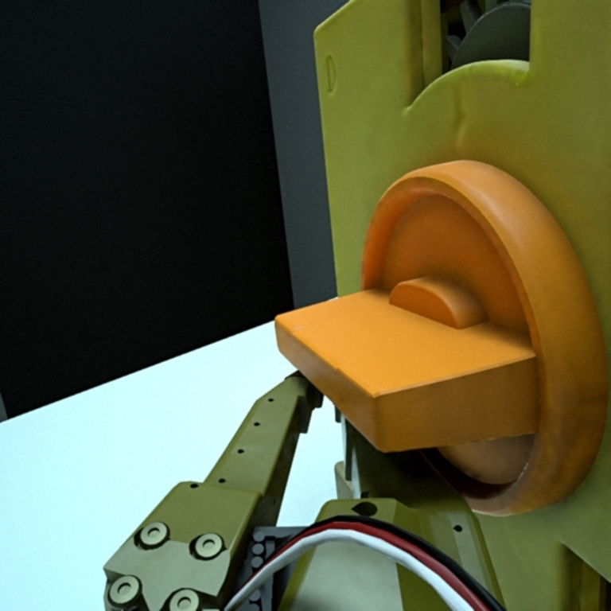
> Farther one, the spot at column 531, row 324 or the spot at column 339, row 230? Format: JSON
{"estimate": "spot at column 339, row 230"}
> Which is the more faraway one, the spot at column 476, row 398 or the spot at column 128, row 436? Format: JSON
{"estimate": "spot at column 128, row 436"}
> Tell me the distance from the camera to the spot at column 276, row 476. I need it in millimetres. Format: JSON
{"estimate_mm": 122}
